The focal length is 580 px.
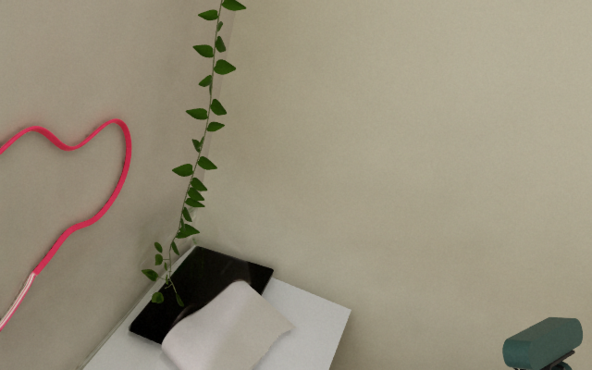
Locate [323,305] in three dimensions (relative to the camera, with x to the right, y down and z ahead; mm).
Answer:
(79, 351, 1682)

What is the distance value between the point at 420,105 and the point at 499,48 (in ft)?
0.721

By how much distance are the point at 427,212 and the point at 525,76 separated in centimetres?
41.5

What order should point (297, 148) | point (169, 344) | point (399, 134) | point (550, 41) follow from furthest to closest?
point (297, 148)
point (399, 134)
point (169, 344)
point (550, 41)

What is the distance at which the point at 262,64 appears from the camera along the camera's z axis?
1.483 m

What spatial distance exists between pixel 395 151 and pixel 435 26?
32.0cm

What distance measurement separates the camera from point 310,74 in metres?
1.455

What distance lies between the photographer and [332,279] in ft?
5.526

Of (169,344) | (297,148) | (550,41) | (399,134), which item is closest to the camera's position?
(550,41)

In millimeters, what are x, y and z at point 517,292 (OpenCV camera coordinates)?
(582, 283, 1521)

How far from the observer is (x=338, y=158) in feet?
5.001

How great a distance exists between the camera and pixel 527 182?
1.397 m

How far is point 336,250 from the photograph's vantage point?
164.0 centimetres

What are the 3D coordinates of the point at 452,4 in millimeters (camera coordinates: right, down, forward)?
(349, -403, 1288)

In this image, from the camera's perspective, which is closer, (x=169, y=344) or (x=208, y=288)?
(x=169, y=344)

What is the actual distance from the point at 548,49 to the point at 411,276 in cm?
68.3

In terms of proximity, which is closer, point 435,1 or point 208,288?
point 435,1

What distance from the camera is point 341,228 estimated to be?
1.606 m

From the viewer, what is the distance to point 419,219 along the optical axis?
59.96 inches

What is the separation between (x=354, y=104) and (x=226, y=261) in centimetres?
60.8

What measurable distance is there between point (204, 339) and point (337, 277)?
1.504ft

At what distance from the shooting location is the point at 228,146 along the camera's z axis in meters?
1.612
